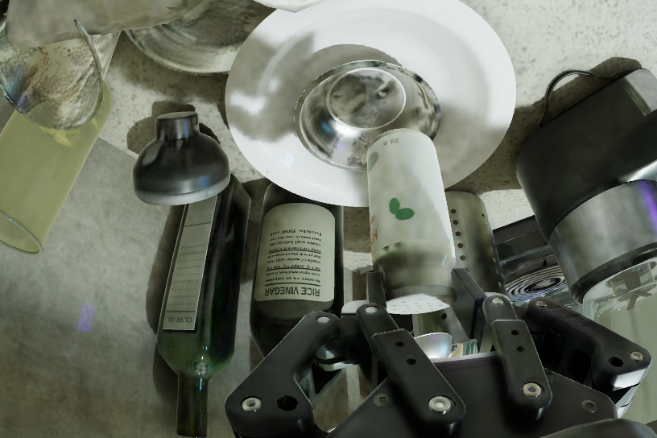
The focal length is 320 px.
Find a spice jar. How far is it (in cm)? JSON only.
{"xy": [398, 196], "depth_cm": 16.7}
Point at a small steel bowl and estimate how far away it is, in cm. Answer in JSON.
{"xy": [314, 112], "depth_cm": 25.6}
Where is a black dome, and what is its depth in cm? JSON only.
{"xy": [162, 163], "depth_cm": 21.7}
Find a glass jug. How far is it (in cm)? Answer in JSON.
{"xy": [43, 159], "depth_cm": 14.2}
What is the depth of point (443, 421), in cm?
6.3
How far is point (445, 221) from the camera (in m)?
0.167
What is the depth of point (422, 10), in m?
0.161
